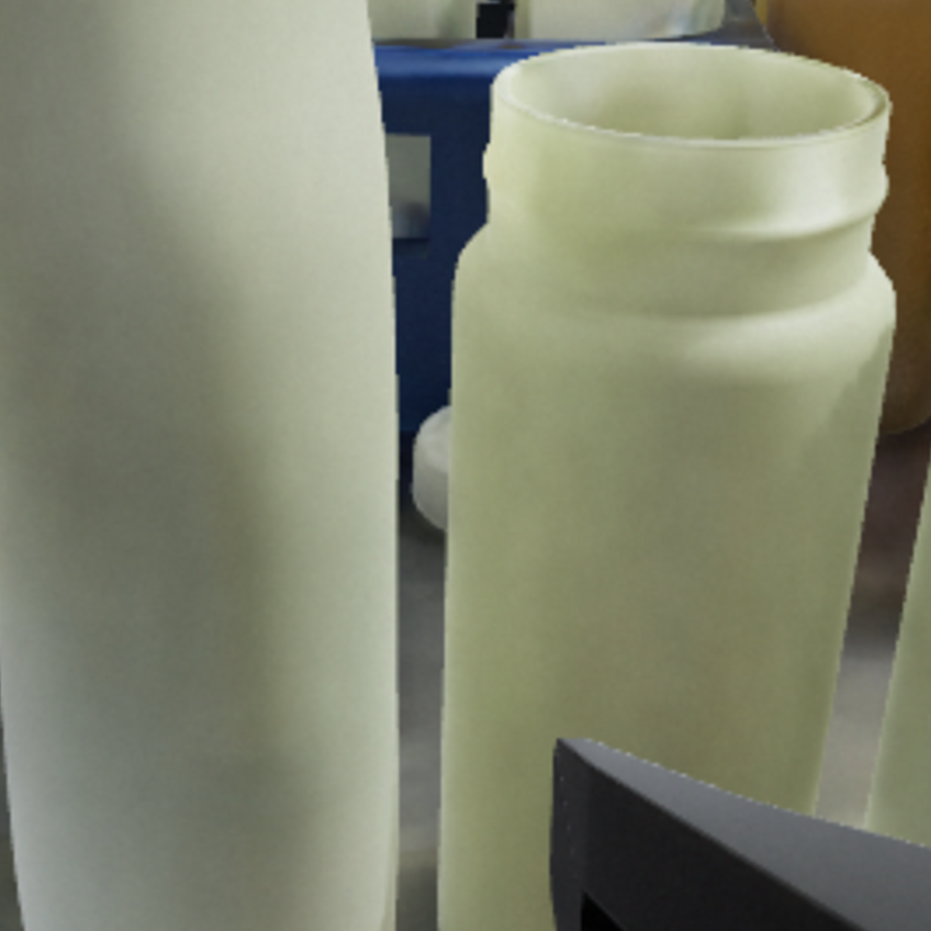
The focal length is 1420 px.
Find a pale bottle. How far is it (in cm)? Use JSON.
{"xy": [733, 260], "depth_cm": 16.6}
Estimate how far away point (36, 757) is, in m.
0.185
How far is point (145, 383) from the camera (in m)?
0.143
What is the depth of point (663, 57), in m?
0.204
